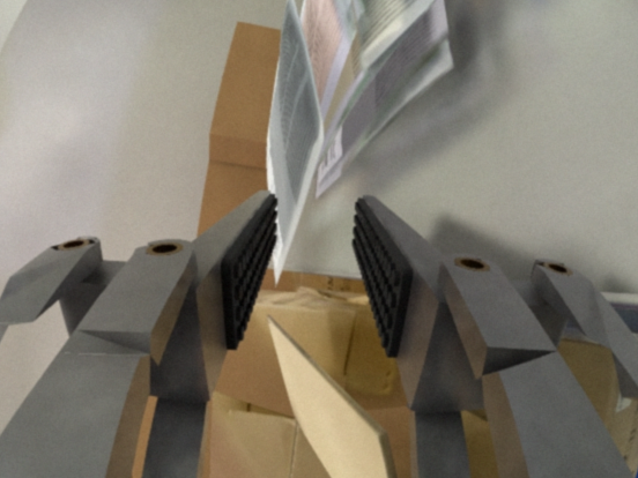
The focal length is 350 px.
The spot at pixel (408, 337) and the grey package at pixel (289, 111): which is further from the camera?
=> the grey package at pixel (289, 111)
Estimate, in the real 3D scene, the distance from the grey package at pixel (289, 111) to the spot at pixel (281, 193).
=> 5.4cm
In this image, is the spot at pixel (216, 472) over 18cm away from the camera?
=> yes
